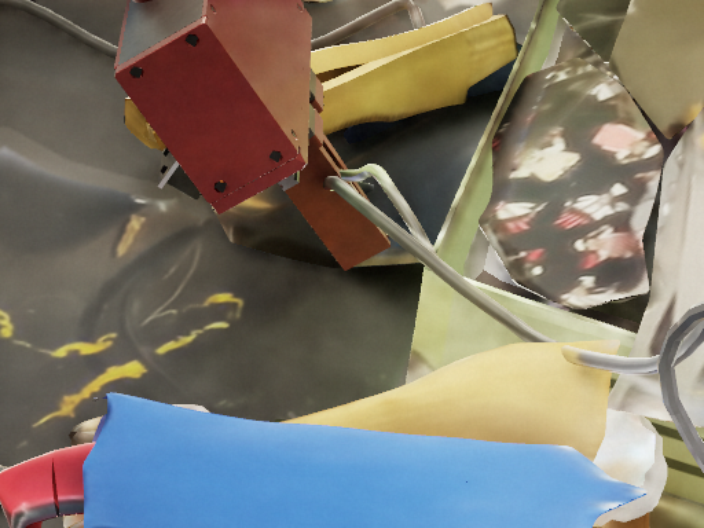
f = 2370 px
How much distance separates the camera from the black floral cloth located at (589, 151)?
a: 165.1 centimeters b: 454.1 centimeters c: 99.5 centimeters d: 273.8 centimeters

c: 99.5 centimeters

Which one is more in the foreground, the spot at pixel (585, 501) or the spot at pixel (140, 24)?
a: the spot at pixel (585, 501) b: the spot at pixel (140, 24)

a: the spot at pixel (585, 501)

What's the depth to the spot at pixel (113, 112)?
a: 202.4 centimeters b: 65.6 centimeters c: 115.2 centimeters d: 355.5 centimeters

c: 115.2 centimeters

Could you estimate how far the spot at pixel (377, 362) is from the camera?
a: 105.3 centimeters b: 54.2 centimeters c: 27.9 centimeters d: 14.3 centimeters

a: 105.3 centimeters

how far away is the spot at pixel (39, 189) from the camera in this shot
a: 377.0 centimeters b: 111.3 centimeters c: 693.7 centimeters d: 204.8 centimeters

b: 111.3 centimeters

